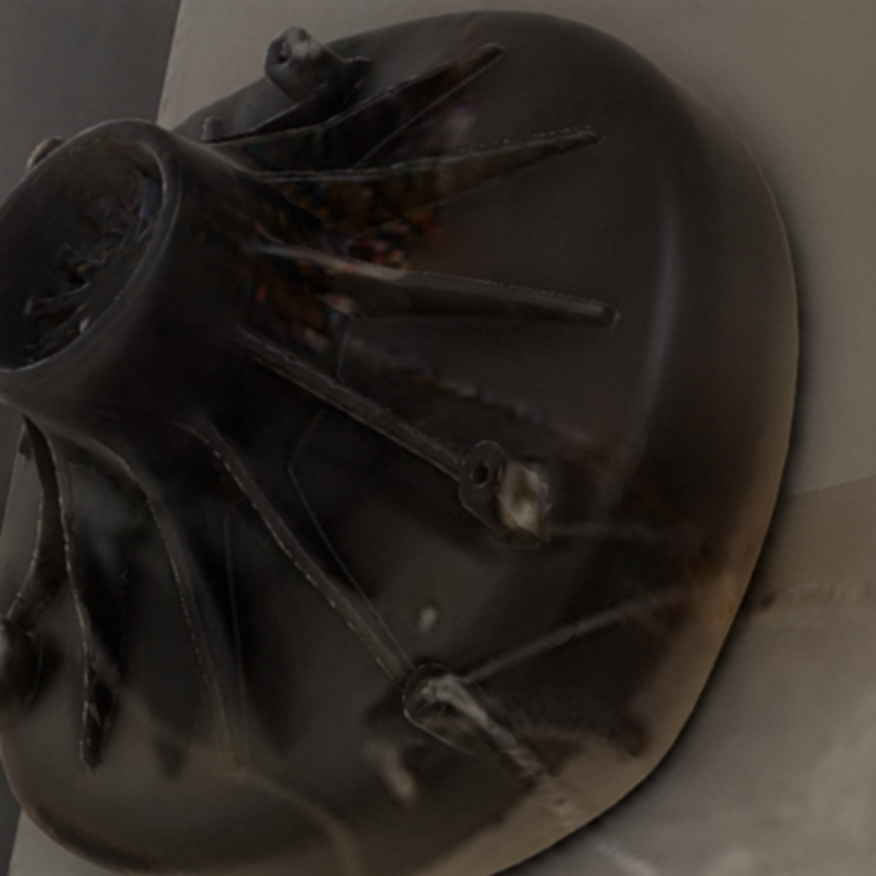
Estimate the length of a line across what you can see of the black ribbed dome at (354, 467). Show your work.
Real size ≈ 8.4 cm
Edges: (14, 463), (782, 473)
Size in the image = √((782 − 14)² + (473 − 463)²) = 768 px
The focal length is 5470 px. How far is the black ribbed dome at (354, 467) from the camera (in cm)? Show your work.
Depth = focal length × real size ÷ size in the image = 5470 × 8.4 ÷ 768 = 59.8 cm
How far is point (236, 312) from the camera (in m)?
0.564
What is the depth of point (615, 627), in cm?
55.3
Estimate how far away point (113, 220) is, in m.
0.585
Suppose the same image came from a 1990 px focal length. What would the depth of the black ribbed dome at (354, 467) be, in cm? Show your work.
Depth = focal length × real size ÷ size in the image = 1990 × 8.4 ÷ 768 = 21.8 cm
